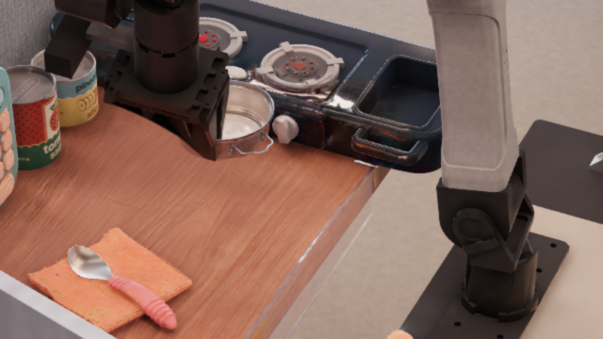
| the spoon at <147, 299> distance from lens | 5.9 feet |
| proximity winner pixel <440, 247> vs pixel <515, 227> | Pixel <515, 227> |
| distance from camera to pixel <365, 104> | 6.6 feet |
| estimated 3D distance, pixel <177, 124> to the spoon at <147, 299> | 0.5 feet |
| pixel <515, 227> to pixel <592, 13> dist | 5.9 feet |
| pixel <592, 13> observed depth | 11.6 feet |
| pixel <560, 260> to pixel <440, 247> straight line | 3.8 feet |
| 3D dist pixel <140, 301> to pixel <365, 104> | 1.1 feet |
